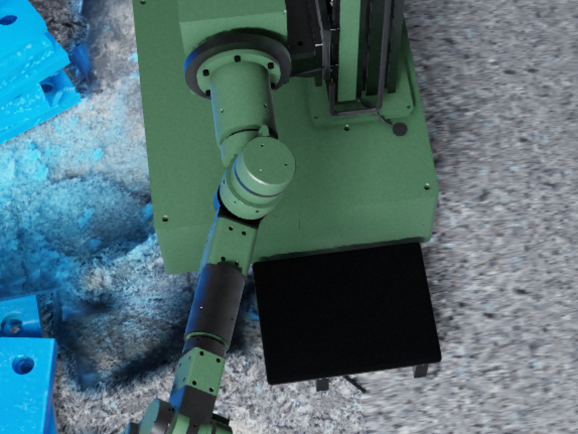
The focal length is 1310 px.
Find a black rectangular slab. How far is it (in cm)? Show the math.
Pixel: (329, 332)
Endpoints: (260, 330), (431, 307)
Span in the image = √((431 - 260)² + (330 - 307)²) = 173 px
Actual span ≈ 31.5 cm
Depth = focal length × actual span / span in the image = 1310 × 31.5 / 173 = 238.5 cm
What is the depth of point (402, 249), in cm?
244.9
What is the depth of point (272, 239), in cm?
239.9
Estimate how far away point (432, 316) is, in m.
2.395
